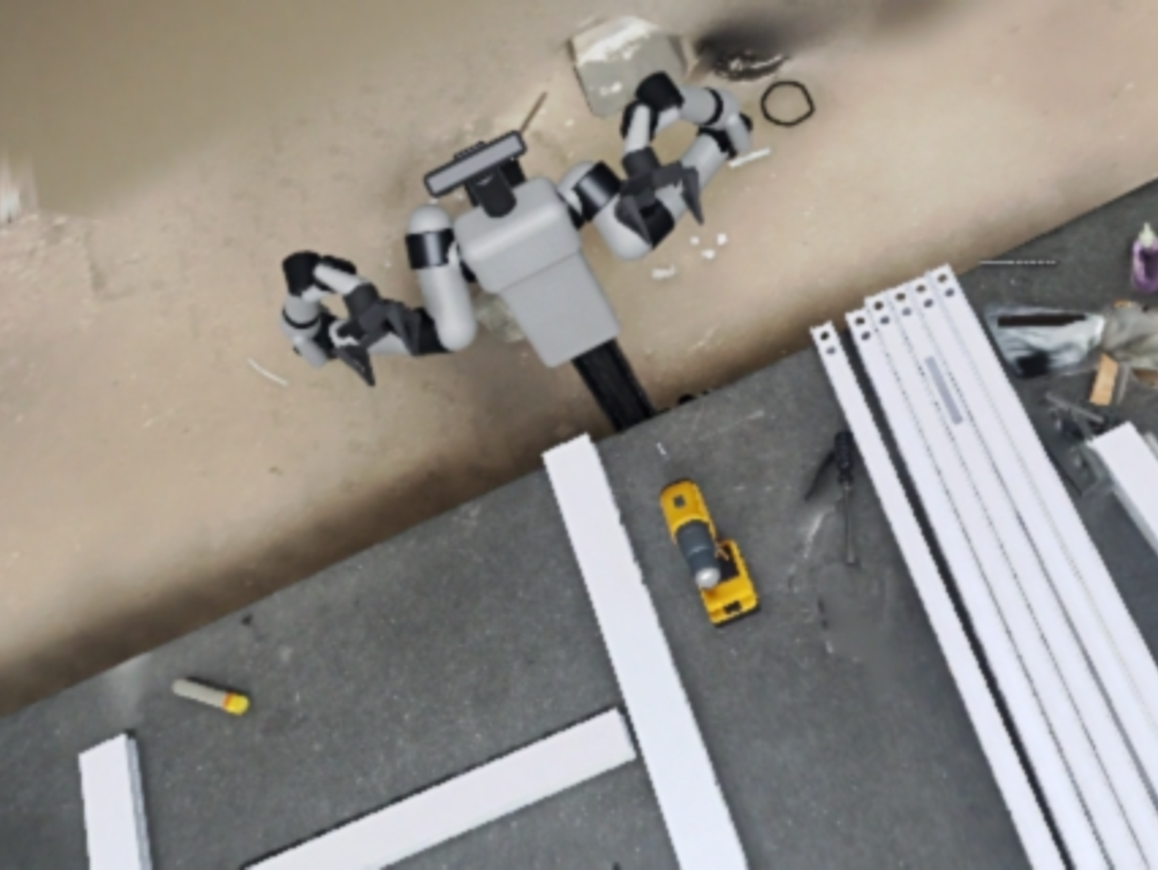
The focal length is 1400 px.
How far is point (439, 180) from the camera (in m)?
2.314
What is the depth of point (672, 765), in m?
2.056
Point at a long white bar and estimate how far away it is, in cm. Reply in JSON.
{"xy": [691, 806], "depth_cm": 201.6}
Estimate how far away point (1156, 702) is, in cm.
185.8
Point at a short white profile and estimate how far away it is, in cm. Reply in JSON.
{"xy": [1137, 488], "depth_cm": 207.1}
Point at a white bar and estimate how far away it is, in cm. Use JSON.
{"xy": [555, 759], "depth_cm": 211.8}
